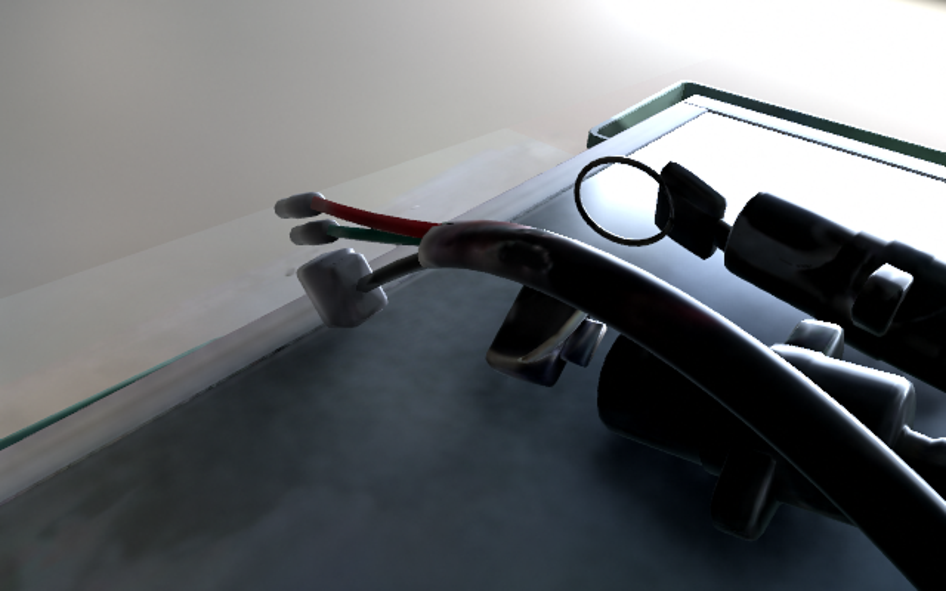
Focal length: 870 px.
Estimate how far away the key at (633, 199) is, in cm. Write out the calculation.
Actual size: about 3.8 cm
Edge pixels: (573, 189), (724, 216)
Apparent size = sqrt((724 - 573)^2 + (216 - 189)^2) = 153 px
Distance = focal length * actual size / apparent size = 870 * 3.8 / 153 = 21.6 cm
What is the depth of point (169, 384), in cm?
15.8
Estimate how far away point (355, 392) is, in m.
0.16
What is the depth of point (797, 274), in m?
0.18
